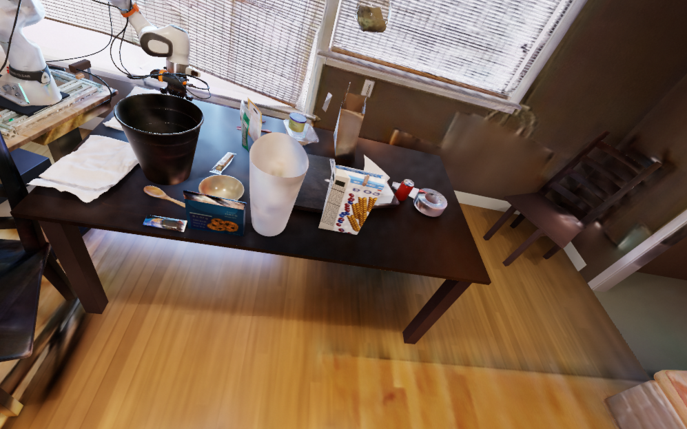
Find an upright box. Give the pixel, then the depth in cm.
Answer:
(227, 212), 114.3 cm

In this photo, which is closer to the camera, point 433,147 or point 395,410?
point 395,410

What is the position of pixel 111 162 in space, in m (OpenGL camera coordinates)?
(-0.903, 0.204, -1.294)

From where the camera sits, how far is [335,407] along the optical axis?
1.602 m

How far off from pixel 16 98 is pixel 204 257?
1.096 metres

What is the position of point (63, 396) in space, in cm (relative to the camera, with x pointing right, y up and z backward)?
(-114.7, -74.6, -137.0)

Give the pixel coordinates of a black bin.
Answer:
(165, 147)

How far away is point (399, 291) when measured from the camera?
7.215 ft

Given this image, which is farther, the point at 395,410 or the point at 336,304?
the point at 336,304

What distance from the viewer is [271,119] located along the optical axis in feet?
6.100

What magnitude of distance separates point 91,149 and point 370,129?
179.3 cm

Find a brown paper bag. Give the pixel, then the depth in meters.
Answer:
(351, 102), 1.783 meters

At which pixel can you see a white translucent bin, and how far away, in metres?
[282, 156], 1.241 metres

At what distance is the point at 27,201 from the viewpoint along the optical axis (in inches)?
43.41

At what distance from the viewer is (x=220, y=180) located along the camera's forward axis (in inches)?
53.16

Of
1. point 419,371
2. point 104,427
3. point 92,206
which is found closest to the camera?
point 92,206

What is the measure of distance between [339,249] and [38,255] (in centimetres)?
116.7

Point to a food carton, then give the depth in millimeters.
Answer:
(351, 191), 1214 millimeters

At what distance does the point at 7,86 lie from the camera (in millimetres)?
1340

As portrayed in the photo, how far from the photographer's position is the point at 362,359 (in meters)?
1.808

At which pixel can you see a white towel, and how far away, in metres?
[84,181], 1.203 metres

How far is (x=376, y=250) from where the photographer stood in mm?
1359

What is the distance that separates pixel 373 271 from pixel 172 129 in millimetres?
1478
